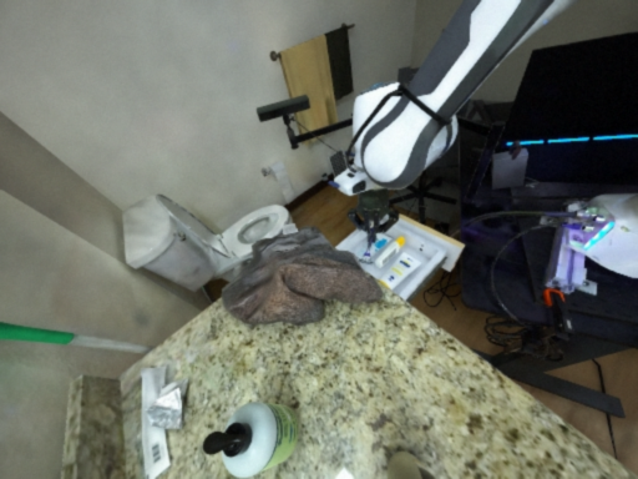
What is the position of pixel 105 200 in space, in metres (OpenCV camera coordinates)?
(-1.124, -0.206, 1.084)

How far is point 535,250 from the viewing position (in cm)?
53.7

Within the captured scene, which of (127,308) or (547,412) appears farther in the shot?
(127,308)

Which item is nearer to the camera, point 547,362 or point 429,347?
point 429,347

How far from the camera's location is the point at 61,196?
0.765m

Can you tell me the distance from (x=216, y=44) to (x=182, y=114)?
16.02 inches

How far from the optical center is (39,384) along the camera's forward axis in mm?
340

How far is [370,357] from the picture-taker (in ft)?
1.215

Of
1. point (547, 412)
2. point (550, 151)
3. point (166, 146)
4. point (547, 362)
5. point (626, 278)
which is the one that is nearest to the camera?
point (547, 412)

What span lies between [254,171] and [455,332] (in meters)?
1.654

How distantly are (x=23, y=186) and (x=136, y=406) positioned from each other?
2.504 ft

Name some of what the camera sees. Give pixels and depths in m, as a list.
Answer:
- white wrapper [153,448]: 0.344 m
- toilet lid [172,203]: 1.065 m
- toilet tank [150,231]: 0.853 m
- grey brown towel [308,260]: 0.440 m

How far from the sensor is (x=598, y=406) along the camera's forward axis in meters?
0.780

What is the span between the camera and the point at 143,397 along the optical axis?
1.296ft

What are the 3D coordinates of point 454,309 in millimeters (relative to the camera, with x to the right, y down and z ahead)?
(754, 393, 1149)

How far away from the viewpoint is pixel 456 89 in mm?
212

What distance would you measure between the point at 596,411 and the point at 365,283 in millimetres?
1238

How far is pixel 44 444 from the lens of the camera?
29.8 cm
